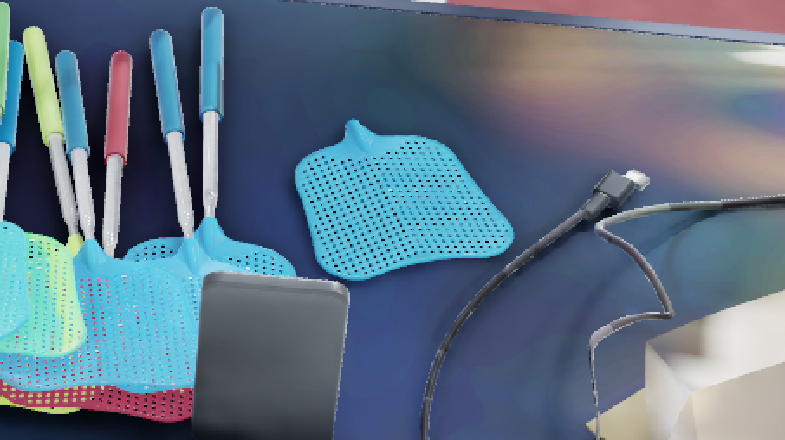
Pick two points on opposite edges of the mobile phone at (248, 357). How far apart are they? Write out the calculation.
Real span ≈ 7.0 cm
Edges: (195, 354), (341, 364)
Apparent span = √((341 − 195)² + (364 − 354)²) = 146 px
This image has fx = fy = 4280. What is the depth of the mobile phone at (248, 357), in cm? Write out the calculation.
Depth = focal length × real span / apparent span = 4280 × 7.0 / 146 = 205.2 cm
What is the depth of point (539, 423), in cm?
214.7
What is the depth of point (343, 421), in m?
2.14
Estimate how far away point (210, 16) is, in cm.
238.0
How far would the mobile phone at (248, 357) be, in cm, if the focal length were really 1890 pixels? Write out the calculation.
Depth = focal length × real span / apparent span = 1890 × 7.0 / 146 = 90.6 cm
